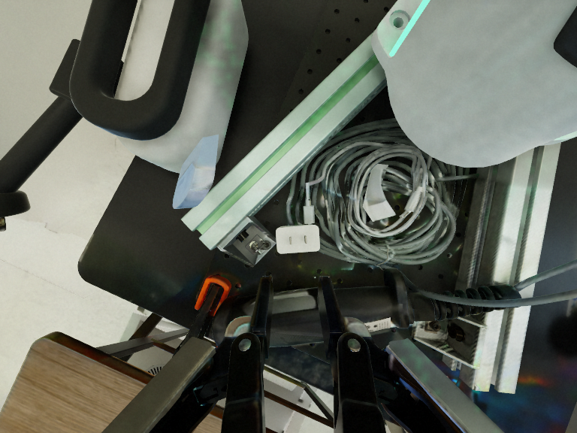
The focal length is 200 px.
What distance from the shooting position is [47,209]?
0.944 metres

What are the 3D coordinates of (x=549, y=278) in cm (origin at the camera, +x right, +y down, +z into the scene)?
(31.2, 7.4, 24.2)

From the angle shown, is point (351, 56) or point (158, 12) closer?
point (158, 12)

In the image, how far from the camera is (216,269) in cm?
22.4

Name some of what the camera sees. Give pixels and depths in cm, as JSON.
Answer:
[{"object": "white charger", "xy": [310, 236], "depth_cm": 17.7}]

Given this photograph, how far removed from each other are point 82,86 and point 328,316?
199 millimetres

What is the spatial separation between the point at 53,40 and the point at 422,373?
168.4 cm

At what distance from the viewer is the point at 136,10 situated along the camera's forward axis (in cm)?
94.8

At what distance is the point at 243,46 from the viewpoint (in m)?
0.208

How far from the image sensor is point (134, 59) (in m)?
0.147

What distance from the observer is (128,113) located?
0.412 ft

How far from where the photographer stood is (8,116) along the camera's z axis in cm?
94.4

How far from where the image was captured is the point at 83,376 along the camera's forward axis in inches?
9.45

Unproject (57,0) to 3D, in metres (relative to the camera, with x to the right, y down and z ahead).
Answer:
(-1.078, -1.008, 0.946)

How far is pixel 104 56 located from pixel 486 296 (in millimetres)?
335

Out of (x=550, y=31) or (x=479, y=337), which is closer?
(x=550, y=31)

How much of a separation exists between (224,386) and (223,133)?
20.4 centimetres

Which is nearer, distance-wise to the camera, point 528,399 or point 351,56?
point 351,56
